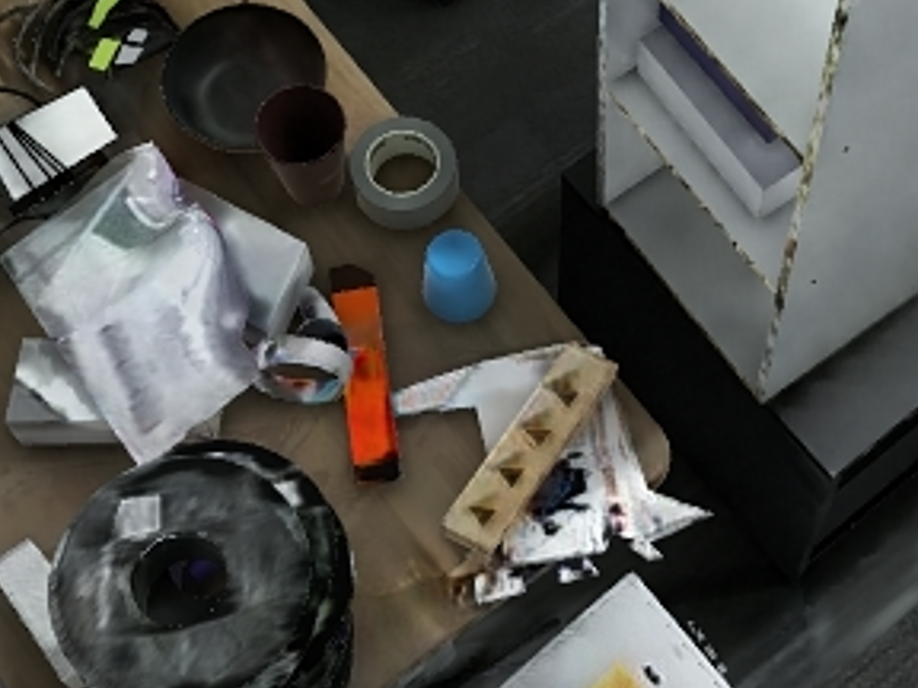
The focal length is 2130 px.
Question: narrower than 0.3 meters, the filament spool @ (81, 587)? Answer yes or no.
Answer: yes

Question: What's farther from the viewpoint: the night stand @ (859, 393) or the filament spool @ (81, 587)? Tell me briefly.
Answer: The night stand is more distant.

